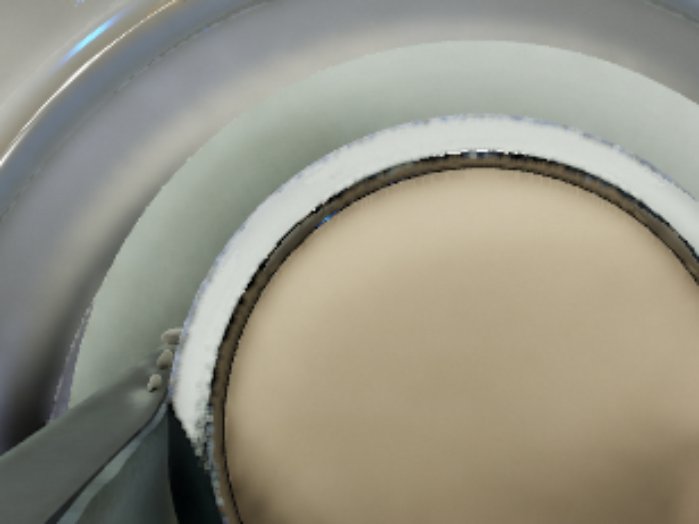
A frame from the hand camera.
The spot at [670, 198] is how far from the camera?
119 millimeters
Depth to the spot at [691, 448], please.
116 millimeters
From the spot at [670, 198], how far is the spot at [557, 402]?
17 millimeters
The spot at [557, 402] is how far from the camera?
116 millimeters
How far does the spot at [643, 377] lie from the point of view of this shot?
116 millimeters
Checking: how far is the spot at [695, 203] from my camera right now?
120 millimeters
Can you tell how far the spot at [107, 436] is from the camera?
116 millimeters
